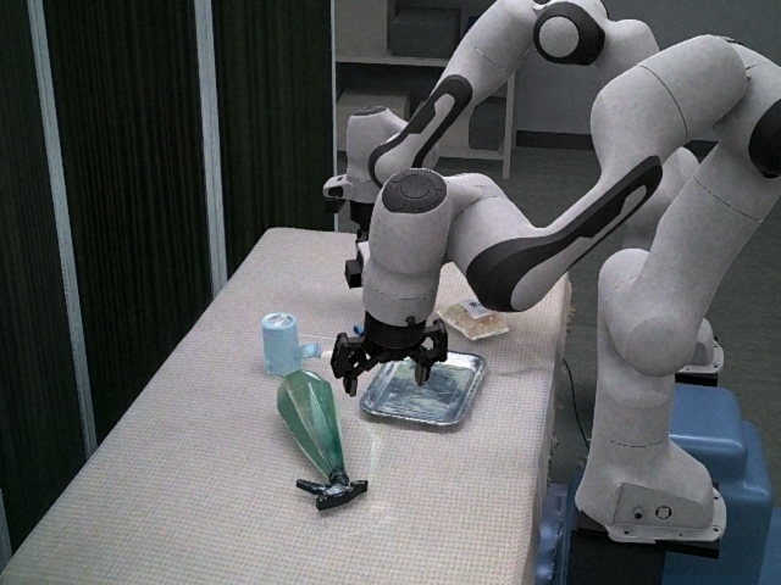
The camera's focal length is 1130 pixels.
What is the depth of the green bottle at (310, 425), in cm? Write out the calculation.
Actual span: about 8.9 cm
Endpoints: (293, 434), (339, 411)
Span in pixels = sqrt((339 - 293)^2 + (434 - 411)^2) = 51 px
Distance = focal length * actual span / span in pixels = 1130 * 8.9 / 51 = 197.2 cm
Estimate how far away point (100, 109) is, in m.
2.475
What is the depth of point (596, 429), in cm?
165.2
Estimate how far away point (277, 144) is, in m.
3.105
